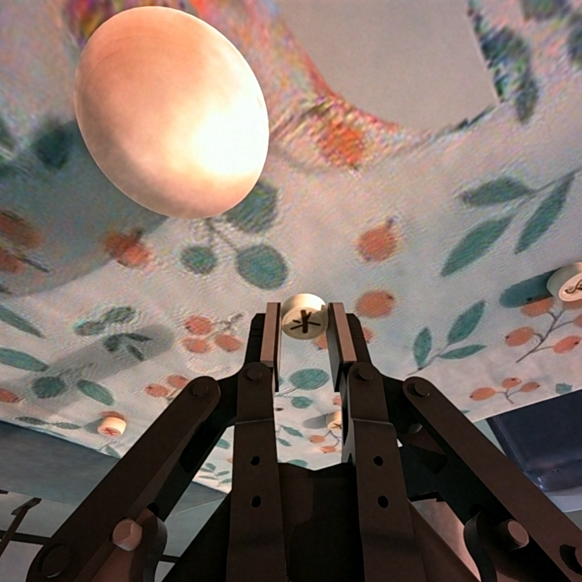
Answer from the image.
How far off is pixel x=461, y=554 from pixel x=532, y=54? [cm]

I get 58.3cm.

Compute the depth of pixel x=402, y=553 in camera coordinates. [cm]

Maybe 5.8cm.

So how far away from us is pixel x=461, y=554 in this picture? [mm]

About 405mm.

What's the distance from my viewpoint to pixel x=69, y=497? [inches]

Looks like 18.1in.

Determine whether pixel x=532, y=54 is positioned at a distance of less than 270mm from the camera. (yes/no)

Yes.

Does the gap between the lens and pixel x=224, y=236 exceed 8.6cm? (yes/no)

Yes.

